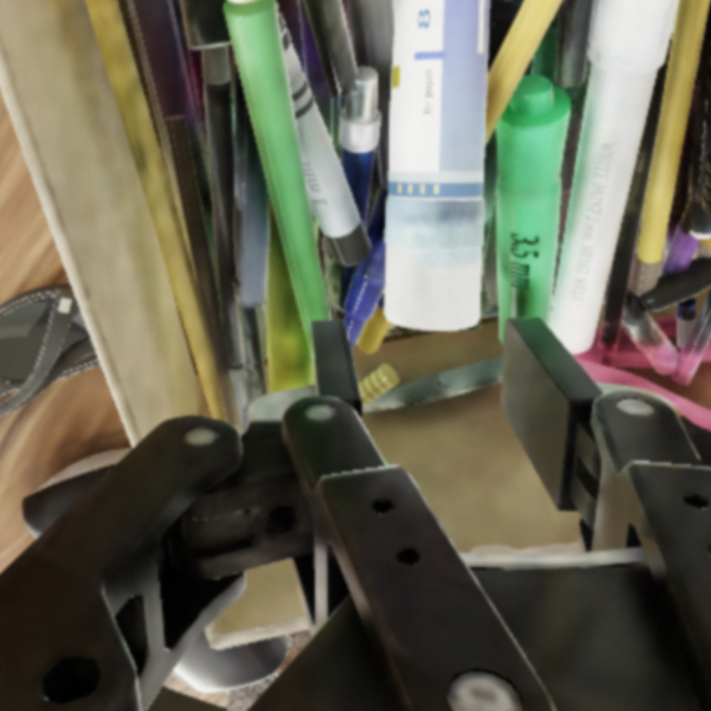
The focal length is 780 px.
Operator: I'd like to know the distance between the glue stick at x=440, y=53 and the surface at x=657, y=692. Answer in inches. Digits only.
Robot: 5
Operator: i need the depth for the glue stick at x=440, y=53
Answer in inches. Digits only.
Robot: 7
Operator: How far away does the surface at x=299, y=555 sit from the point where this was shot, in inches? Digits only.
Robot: 5
